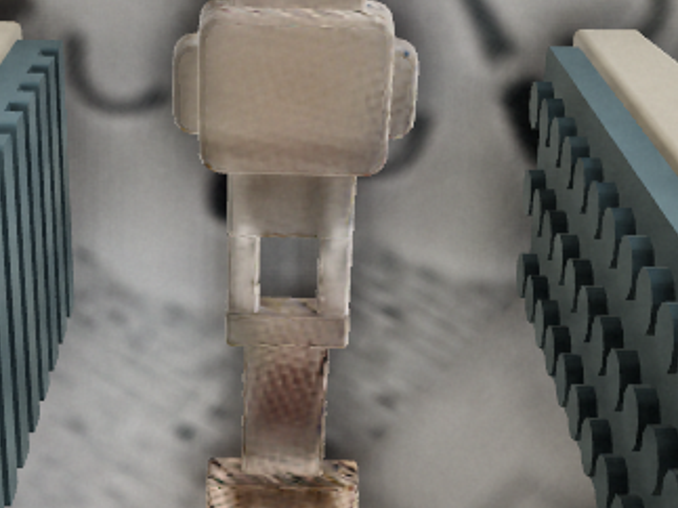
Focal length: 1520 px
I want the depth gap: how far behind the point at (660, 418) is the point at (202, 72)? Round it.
3cm

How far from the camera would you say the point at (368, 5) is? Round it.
10cm

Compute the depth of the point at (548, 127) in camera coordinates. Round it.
9cm

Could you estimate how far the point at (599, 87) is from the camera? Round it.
9cm

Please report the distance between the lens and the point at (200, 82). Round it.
10cm

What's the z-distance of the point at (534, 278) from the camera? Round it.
10cm

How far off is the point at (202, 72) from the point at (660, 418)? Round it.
4cm

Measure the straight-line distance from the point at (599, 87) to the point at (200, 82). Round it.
3cm

